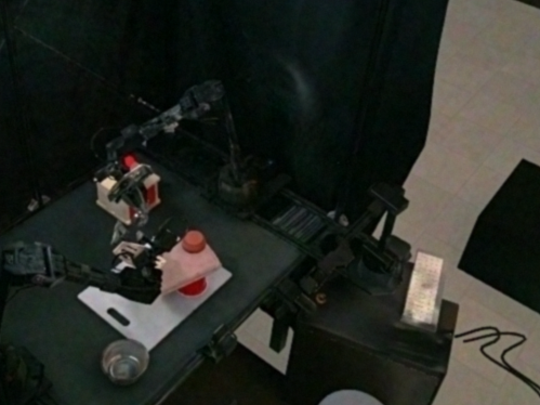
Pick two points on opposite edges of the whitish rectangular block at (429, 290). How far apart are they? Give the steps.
Actual span ≈ 11.4 cm
Edge pixels: (409, 286), (442, 294)
Apparent span = sqrt((442 - 409)^2 + (294 - 286)^2) = 34 px
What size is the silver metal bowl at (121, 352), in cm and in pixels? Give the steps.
Actual span ≈ 11.9 cm
Edge pixels: (108, 377), (141, 343)
Apparent span = sqrt((141 - 108)^2 + (377 - 343)^2) = 47 px
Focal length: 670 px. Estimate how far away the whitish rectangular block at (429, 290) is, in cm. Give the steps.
Distance from the camera = focal length * actual span / apparent span = 670 * 11.4 / 34 = 224.6 cm
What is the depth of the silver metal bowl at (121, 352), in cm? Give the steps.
Distance from the camera = focal length * actual span / apparent span = 670 * 11.9 / 47 = 169.6 cm
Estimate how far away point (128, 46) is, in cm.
216.2
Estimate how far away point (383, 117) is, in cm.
192.8
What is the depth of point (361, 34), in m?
1.823
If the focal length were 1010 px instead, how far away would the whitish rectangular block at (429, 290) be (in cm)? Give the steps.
Distance from the camera = focal length * actual span / apparent span = 1010 * 11.4 / 34 = 338.6 cm
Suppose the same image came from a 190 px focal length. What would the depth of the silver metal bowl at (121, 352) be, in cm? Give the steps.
Distance from the camera = focal length * actual span / apparent span = 190 * 11.9 / 47 = 48.1 cm
